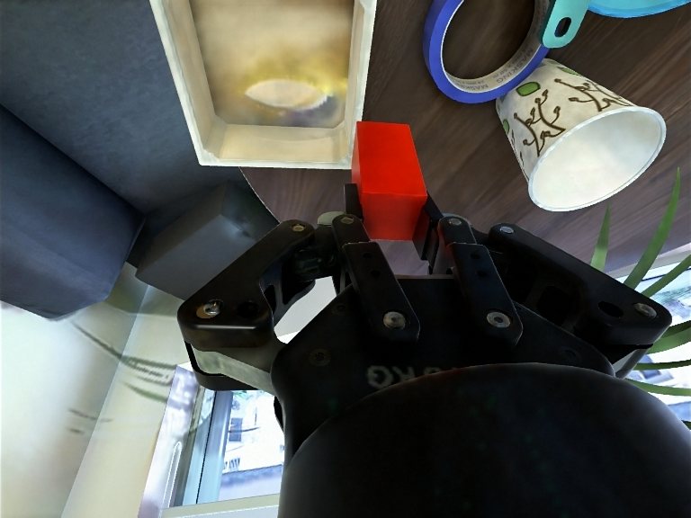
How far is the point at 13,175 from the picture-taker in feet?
2.873

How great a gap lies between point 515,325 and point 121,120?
117.6 cm

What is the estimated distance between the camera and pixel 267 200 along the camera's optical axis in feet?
1.284

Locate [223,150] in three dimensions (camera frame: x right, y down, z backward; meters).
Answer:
(-0.102, -0.091, -0.281)

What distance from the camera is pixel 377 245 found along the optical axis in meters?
0.106

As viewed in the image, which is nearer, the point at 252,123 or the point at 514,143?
the point at 514,143

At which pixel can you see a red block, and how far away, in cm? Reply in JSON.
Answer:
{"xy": [381, 199], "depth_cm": 14.3}

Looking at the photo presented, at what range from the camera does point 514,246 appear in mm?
120

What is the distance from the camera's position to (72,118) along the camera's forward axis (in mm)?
934

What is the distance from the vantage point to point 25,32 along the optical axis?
0.777 m

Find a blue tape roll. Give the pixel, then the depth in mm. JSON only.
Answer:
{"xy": [431, 52], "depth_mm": 257}

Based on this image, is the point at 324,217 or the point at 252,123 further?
the point at 252,123

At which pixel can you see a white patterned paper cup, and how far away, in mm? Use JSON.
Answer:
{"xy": [585, 158], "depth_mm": 286}

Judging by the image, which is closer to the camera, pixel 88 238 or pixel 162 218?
pixel 88 238

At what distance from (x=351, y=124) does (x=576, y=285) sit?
207 mm

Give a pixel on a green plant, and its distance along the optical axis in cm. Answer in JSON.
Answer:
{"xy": [647, 264], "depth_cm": 30.3}

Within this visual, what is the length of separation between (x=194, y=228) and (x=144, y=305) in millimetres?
685

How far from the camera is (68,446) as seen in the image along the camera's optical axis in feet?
3.668

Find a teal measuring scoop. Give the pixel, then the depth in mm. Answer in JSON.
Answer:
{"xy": [565, 10], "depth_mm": 200}

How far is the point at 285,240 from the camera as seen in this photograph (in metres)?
0.113

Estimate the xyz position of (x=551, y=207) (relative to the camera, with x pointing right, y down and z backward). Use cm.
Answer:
(16.9, -4.2, -27.4)
